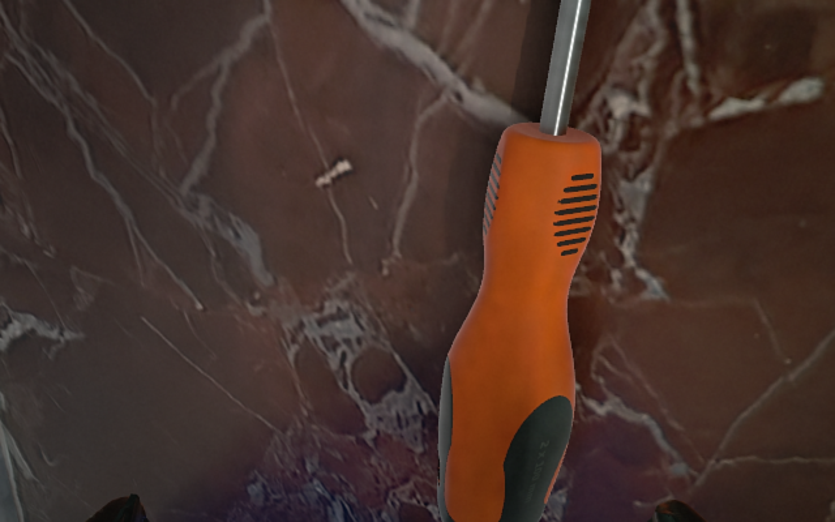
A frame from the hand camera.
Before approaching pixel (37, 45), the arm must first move 0.103 m left and 0.034 m up.
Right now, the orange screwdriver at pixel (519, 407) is 0.052 m from the gripper tips.
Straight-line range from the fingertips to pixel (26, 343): 0.223 m.
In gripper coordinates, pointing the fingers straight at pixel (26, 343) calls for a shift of 0.143 m left and 0.080 m down.
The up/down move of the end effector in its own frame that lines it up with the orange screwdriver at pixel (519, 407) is 0.016 m down.
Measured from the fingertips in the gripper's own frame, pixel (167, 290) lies 0.073 m left, 0.037 m down and 0.121 m forward.
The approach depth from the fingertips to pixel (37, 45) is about 0.141 m.
